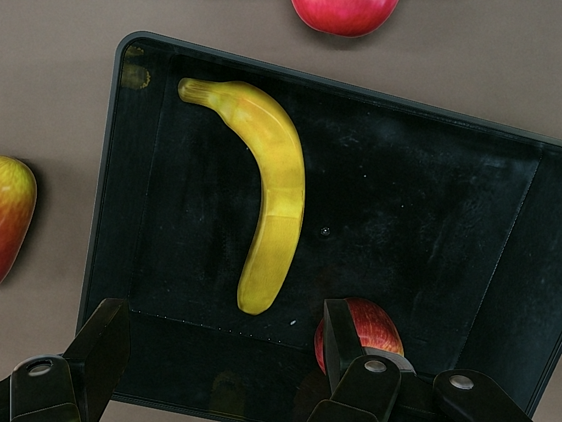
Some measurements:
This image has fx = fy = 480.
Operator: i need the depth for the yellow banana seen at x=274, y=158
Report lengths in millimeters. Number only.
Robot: 348
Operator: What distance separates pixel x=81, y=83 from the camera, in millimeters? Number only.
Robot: 371
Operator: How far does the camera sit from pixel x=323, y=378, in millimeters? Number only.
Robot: 406
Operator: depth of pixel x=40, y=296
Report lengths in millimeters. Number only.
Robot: 423
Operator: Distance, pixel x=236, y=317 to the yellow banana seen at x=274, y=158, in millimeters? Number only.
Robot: 159
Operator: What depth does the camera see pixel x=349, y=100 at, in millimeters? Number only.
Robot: 376
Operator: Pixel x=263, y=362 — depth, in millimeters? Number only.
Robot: 405
